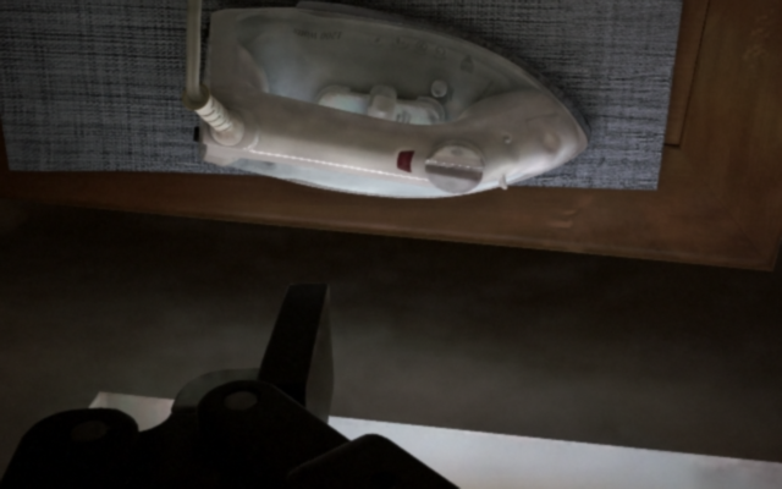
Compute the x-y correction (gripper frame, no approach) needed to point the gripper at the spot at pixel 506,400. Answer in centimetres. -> 3.3 cm to the right; 23.8 cm down.
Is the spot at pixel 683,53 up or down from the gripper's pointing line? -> Down.
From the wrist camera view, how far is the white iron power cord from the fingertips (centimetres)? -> 29.1 cm.
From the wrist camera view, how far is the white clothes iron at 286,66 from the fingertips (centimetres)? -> 38.5 cm.
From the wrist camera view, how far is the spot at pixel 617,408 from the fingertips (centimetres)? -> 44.2 cm.
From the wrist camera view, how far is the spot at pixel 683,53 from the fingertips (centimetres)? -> 44.8 cm.
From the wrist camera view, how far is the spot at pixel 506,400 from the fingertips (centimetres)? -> 42.4 cm.
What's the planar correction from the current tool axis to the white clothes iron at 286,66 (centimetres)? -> 10.5 cm to the left; 2.4 cm down.
